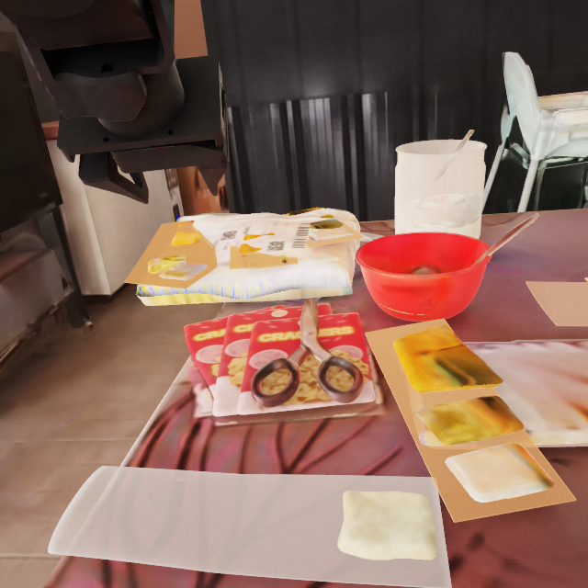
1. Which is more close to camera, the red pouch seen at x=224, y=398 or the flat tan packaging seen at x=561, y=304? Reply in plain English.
Of the two, the red pouch seen at x=224, y=398 and the flat tan packaging seen at x=561, y=304, the one nearest the camera is the flat tan packaging.
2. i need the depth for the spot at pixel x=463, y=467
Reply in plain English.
Judging by eye, the spot at pixel x=463, y=467 is 0.235 m from the camera.
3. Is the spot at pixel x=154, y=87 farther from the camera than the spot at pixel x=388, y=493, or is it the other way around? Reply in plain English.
Out of the spot at pixel x=154, y=87 and the spot at pixel x=388, y=493, the one further from the camera is the spot at pixel x=154, y=87.
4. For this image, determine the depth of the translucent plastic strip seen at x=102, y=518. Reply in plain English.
From the lens, the translucent plastic strip seen at x=102, y=518 is about 0.234 m away.
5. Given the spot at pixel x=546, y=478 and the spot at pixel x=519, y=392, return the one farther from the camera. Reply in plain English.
Of the spot at pixel x=546, y=478 and the spot at pixel x=519, y=392, the one sitting further away is the spot at pixel x=519, y=392.
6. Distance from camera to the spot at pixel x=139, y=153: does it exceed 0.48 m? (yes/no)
No
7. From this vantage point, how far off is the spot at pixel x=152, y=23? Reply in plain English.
The z-distance from the camera to the spot at pixel x=152, y=23 is 0.266 m.
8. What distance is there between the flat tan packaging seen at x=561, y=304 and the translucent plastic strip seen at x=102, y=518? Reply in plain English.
Measured in 3D, the distance from the flat tan packaging seen at x=561, y=304 to the translucent plastic strip seen at x=102, y=518 is 0.249 m.
